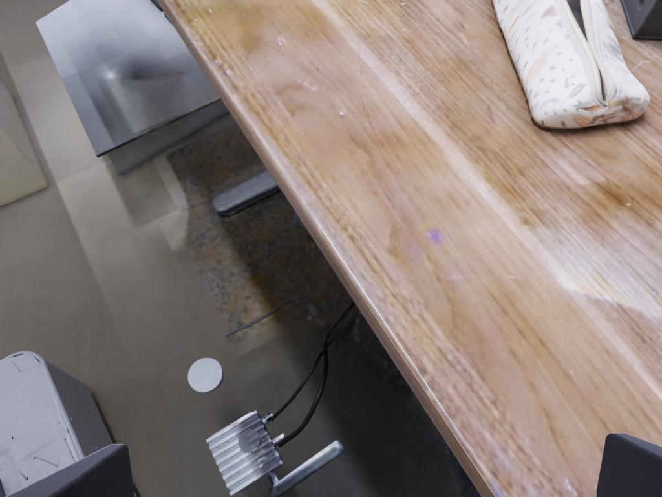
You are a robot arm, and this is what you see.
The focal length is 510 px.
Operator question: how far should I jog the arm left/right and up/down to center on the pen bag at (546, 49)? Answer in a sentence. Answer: Shift 15.0 cm to the right and 9.7 cm up.
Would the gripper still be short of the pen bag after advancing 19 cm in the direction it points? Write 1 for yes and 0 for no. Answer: 1
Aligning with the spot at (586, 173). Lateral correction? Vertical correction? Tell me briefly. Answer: Approximately 17.0 cm to the right and 1.5 cm up.
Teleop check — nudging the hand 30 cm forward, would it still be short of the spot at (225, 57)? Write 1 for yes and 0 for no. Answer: 1
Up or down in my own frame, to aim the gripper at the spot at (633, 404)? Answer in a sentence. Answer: In the gripper frame, pointing straight at the spot at (633, 404) requires the gripper to move down.
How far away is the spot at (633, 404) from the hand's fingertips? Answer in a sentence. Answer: I'd put it at 24.7 cm.
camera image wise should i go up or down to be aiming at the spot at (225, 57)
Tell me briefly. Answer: Up.
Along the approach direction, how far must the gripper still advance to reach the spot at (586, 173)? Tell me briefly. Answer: 27.5 cm from the fingertips.
